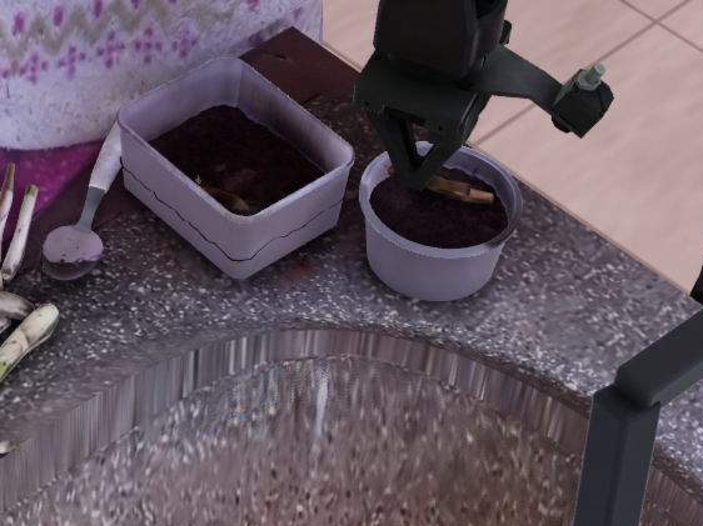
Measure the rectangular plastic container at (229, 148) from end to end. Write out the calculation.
Real size ≈ 14.1 cm
Edges: (149, 91), (318, 235)
Size in pixels = √((318 - 149)² + (235 - 91)²) = 222 px
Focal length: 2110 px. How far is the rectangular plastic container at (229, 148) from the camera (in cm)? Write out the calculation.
Depth = focal length × real size / size in pixels = 2110 × 14.1 / 222 = 134.0 cm
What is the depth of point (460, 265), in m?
1.29
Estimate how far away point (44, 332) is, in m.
1.25
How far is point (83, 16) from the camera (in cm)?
135.2
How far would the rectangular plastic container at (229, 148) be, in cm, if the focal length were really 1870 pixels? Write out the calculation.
Depth = focal length × real size / size in pixels = 1870 × 14.1 / 222 = 118.8 cm
